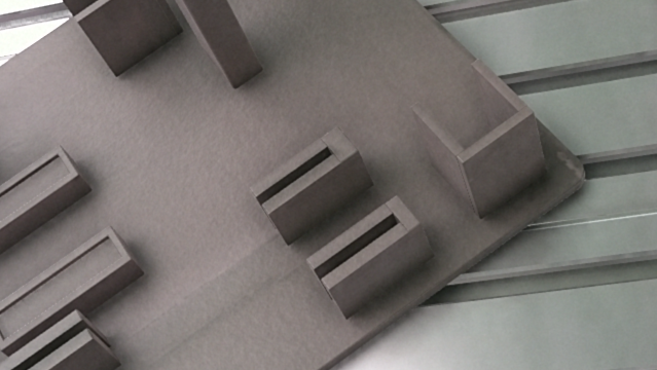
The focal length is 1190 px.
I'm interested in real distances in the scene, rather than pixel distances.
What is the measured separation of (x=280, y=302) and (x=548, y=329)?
93mm

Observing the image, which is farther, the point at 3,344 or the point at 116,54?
the point at 116,54

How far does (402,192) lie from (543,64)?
7.4cm

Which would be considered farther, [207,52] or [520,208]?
[207,52]

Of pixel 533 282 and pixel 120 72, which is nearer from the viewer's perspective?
pixel 533 282

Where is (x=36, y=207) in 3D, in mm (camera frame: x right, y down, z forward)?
(-112, 9, 453)

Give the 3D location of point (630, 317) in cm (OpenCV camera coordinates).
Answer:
(9.7, 4.3, 38.7)

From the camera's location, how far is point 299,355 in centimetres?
40.5

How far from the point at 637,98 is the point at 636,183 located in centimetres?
3.5

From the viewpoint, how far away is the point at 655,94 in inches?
16.78

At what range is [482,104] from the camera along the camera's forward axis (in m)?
0.420

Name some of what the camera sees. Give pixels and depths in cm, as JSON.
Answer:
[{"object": "parts holder", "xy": [258, 127], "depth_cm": 45.8}]

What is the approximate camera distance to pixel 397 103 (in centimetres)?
44.7

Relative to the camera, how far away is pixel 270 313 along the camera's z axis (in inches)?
16.36

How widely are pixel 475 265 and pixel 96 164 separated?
159 mm

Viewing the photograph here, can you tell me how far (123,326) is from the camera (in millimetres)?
429

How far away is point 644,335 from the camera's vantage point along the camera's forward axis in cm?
38.3

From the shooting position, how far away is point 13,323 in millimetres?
429
